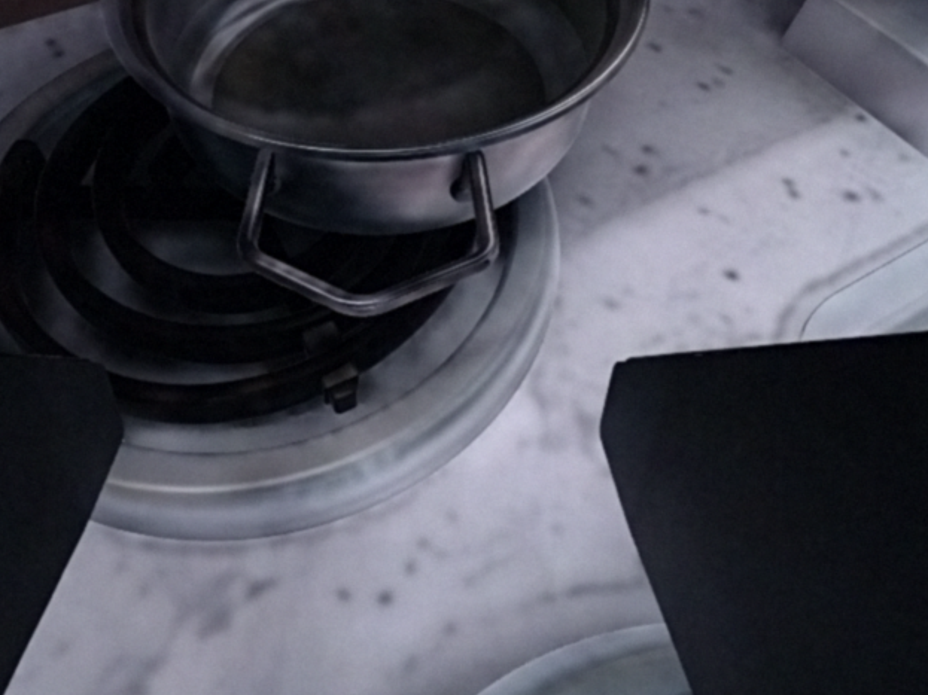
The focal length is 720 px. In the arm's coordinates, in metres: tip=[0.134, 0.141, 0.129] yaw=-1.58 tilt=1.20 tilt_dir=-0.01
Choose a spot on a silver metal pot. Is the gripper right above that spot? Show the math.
Silver metal pot: at (373, 61)
Spot straight below the gripper: (372, 516)
Error right in the picture ≈ -0.001 m
Error up in the picture ≈ 0.097 m
Picture right, in the arm's axes = (cos(yaw), sin(yaw)) = (cos(-1.58), sin(-1.58)) = (-0.009, -1.000)
Picture up, in the arm's axes = (-sin(yaw), cos(yaw)) = (1.000, -0.009)
Move = error right * picture right + error up * picture up = -0.001 * (-0.009, -1.000) + 0.097 * (1.000, -0.009) = (0.097, 0.000) m
Goal = tip + move = (0.134, 0.141) + (0.097, 0.000) = (0.231, 0.141) m
Distance to move = sqrt(0.097^2 + 0.000^2) = 0.097 m
Lined up (within 0.02 m)? 0.097 >= 0.02, so no
